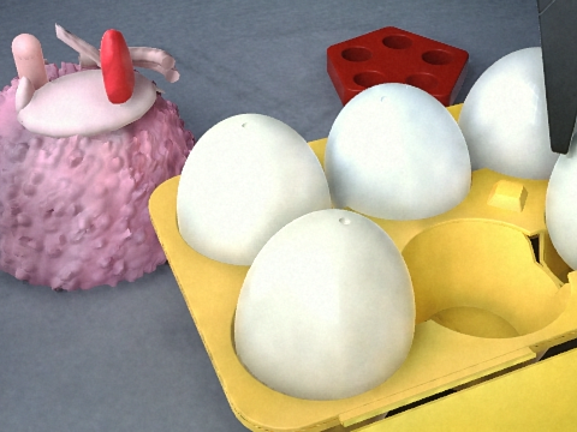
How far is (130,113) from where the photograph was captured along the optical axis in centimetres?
22.9

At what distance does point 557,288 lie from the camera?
209mm

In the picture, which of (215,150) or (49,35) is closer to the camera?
(215,150)

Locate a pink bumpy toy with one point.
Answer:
(63, 165)

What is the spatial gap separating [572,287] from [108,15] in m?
0.254

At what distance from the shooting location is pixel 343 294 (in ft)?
0.546

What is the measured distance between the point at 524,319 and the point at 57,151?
133 millimetres

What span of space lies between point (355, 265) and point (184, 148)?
0.327 ft

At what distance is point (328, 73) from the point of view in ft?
1.072

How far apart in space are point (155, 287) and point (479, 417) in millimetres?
105

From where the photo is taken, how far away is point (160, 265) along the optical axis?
0.812 ft

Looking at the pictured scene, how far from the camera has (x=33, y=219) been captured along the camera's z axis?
230mm

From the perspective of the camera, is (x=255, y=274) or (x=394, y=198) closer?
(x=255, y=274)

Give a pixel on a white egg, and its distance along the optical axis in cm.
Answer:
(394,138), 20.7 cm

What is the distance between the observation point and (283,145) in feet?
0.656

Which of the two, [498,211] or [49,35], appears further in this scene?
[49,35]

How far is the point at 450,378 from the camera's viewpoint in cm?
17.7

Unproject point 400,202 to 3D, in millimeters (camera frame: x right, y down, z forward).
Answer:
(29, -4, 213)

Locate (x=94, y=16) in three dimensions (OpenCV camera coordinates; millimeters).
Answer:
(-87, -90, 372)
